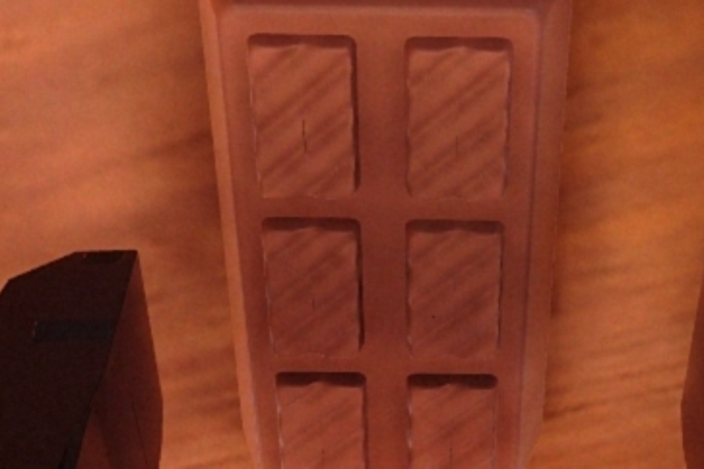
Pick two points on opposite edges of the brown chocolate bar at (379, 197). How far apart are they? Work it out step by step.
Physical span ≈ 3.3 cm
Endpoints: (219, 197), (558, 197)
Apparent span = 558 - 219 = 339 px
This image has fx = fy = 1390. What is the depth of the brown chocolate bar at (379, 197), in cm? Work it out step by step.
Distance = focal length * physical span / apparent span = 1390 * 3.3 / 339 = 13.5 cm
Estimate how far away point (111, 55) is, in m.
0.135
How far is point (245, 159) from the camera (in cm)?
12.8
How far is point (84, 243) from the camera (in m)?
0.148
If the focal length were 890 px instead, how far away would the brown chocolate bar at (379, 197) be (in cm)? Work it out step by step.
Distance = focal length * physical span / apparent span = 890 * 3.3 / 339 = 8.7 cm
